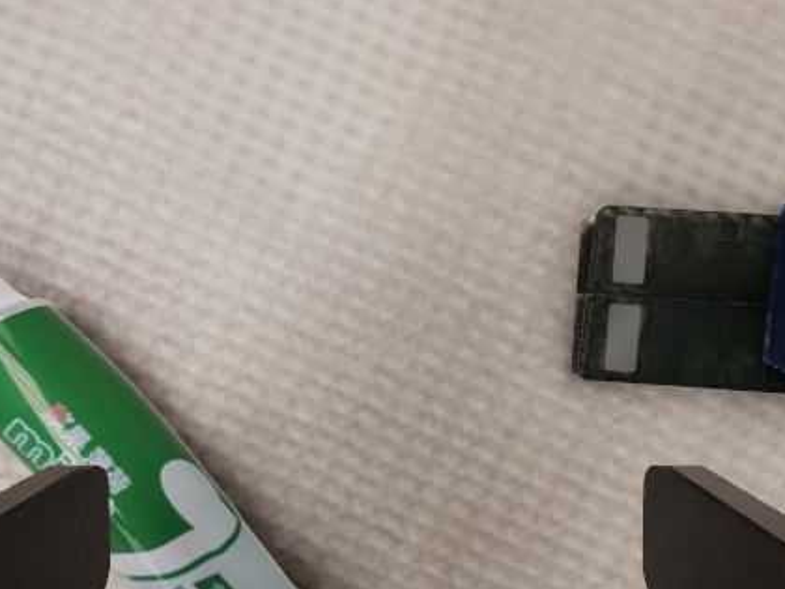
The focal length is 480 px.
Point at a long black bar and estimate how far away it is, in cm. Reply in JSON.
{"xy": [664, 290], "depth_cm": 17.0}
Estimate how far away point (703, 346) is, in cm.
17.0
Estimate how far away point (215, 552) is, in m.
0.158
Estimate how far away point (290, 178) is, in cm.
18.5
